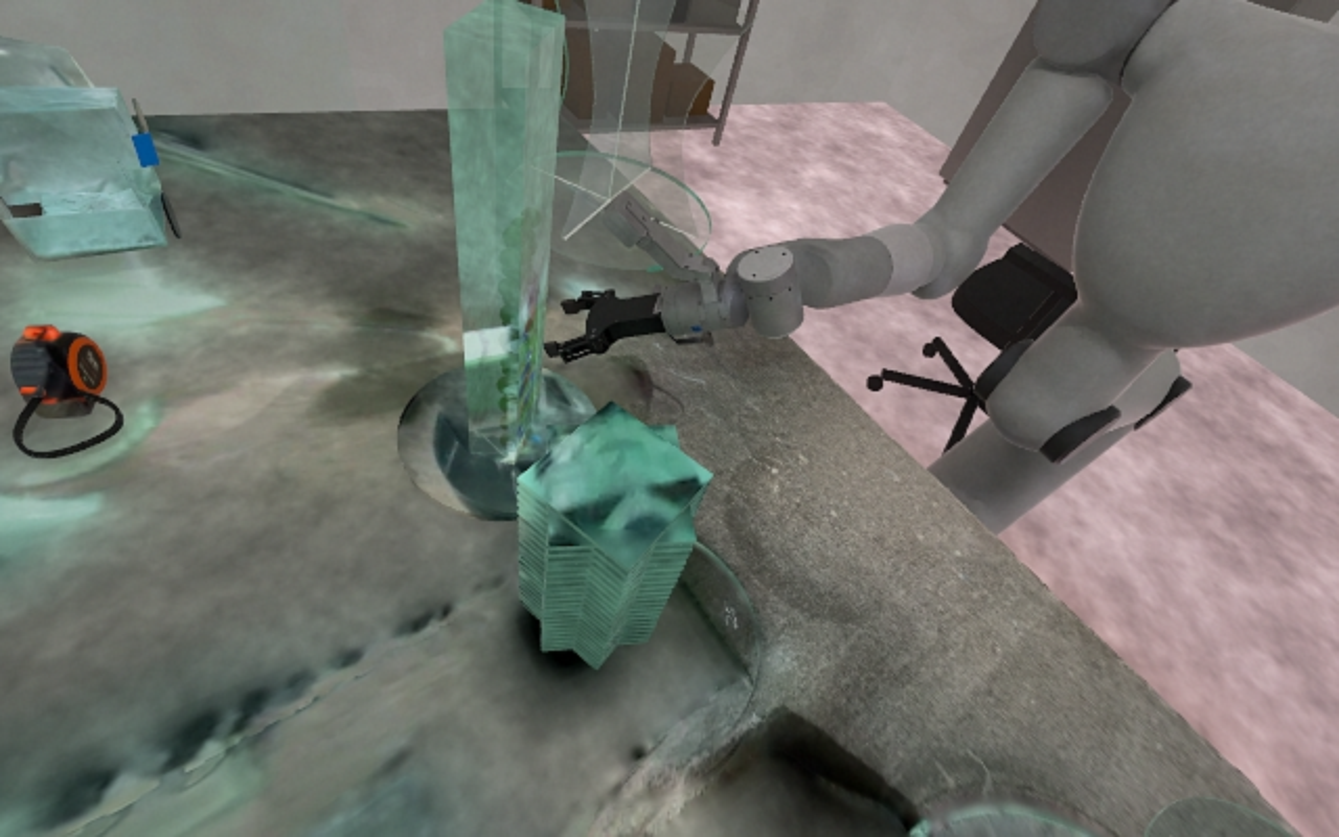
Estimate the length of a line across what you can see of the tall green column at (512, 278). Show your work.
Actual size: about 41.3 cm
Endpoints: (485, 520), (544, 10)
Apparent size = sqrt((544 - 485)^2 + (520 - 10)^2) = 513 px
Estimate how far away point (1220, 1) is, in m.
0.57
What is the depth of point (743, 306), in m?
0.65
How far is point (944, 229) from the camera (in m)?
0.78
